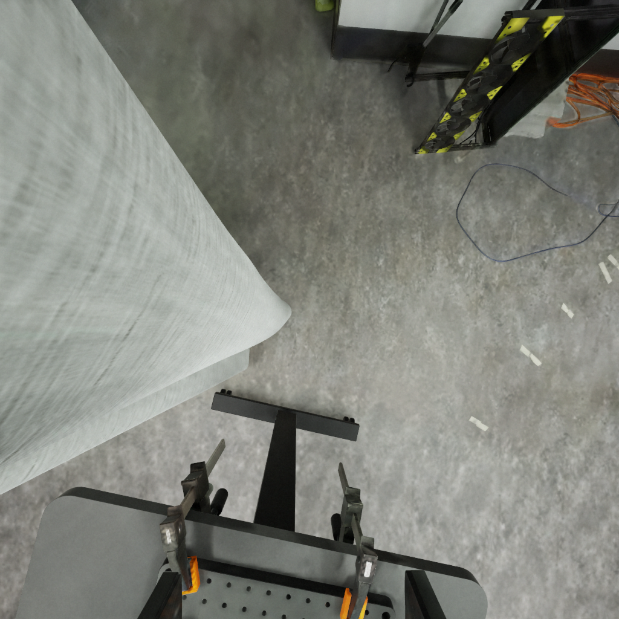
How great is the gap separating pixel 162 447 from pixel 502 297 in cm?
166.4

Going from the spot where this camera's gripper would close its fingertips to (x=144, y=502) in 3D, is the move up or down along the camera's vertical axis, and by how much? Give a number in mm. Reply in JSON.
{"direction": "down", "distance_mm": 150}

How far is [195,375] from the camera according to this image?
0.528 meters

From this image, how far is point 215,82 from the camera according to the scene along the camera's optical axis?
1.367 meters

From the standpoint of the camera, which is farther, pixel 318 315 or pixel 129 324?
pixel 318 315

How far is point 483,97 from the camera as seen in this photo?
1072 mm

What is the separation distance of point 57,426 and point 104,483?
5.401ft

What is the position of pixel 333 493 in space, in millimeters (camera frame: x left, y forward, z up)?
(-109, 1369, -820)

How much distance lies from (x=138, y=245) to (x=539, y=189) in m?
1.832

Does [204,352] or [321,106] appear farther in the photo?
[321,106]

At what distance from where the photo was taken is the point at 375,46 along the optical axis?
132.6cm

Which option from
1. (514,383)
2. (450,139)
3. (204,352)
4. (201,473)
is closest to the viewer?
(204,352)

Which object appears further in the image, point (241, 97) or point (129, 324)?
point (241, 97)

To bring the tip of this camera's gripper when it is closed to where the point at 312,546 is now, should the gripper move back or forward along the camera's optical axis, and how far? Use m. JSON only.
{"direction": "forward", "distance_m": 0.276}

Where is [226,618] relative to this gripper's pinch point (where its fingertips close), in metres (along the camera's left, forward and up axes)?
(0.098, 0.253, -0.275)

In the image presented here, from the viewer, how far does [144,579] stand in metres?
0.398

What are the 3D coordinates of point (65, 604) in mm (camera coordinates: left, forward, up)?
(312, 394, -377)

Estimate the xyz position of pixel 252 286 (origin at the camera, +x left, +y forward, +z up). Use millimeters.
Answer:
(49, 264, 19)

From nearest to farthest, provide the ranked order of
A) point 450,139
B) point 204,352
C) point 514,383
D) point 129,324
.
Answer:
1. point 129,324
2. point 204,352
3. point 450,139
4. point 514,383

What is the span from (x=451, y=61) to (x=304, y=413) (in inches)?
66.40

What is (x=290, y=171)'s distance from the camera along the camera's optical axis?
54.21 inches

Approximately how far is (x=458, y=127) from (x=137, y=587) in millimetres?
1595

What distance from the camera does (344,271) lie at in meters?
1.383

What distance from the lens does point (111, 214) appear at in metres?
0.061

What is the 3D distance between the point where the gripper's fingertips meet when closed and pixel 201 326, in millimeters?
116

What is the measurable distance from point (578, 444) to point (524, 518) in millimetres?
422

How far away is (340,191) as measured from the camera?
1386 mm
